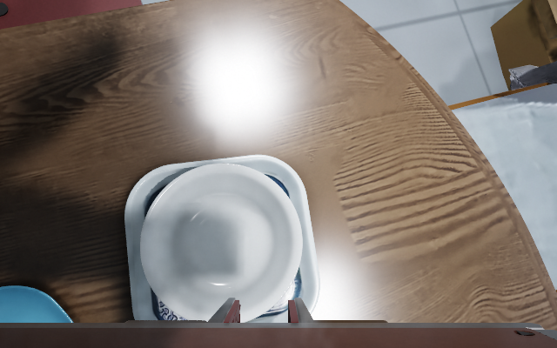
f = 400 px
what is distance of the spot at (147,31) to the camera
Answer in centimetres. 37.0 cm
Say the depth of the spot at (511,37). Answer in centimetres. 123.6 cm
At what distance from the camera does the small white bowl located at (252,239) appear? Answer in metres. 0.339 m
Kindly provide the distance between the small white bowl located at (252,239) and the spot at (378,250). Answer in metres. 0.118 m
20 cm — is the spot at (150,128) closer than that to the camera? nope
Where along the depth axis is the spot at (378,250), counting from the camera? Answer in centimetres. 36.6 cm
